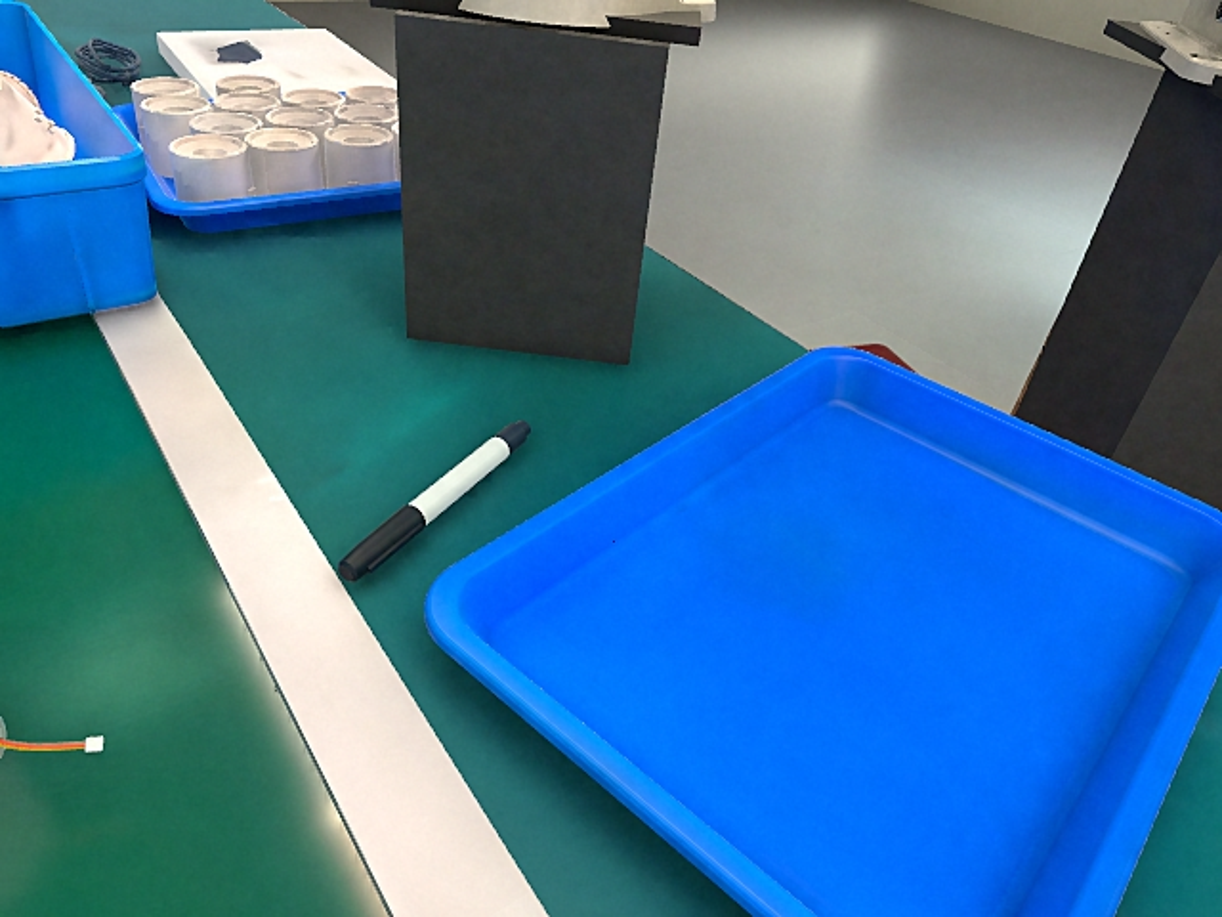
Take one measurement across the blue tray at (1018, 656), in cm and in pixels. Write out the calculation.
Real span ≈ 25.6 cm
Edges: (540, 514), (1166, 792)
Apparent span = sqrt((1166 - 540)^2 + (792 - 514)^2) = 685 px
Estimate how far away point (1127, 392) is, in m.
0.572
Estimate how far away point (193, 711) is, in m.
0.343
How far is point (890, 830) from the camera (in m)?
0.320
